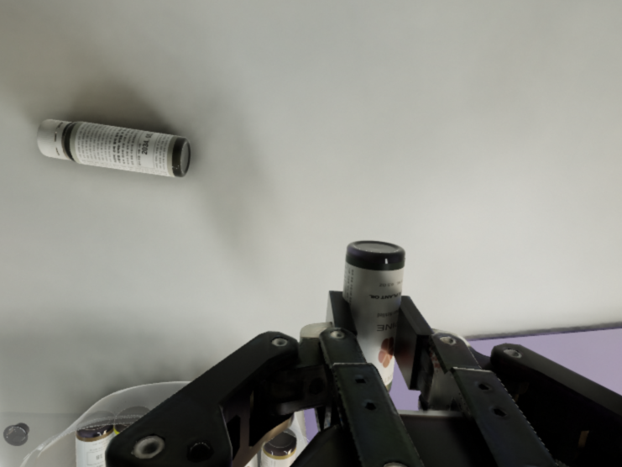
Operator: Which has more distance from the camera: the spot at 577,414 or the spot at 177,304?
1. the spot at 577,414
2. the spot at 177,304
Robot: 2
Operator: How far off is the spot at 577,414 from the spot at 177,304?
1. 337mm
2. 225mm
Robot: 2
Operator: Determine whether the spot at 470,309 or the spot at 126,149 is closer to the camera.
1. the spot at 470,309
2. the spot at 126,149
Robot: 2
Operator: camera to the spot at 274,130 distance pls
1. 335mm
2. 237mm
3. 472mm
Robot: 2
Operator: Distance of the spot at 609,301 from the lens?
1. 269mm
2. 456mm
Robot: 1
Operator: At what distance from the camera does the spot at 190,117 appear?
1. 332mm
2. 165mm
3. 117mm
4. 234mm
Robot: 4
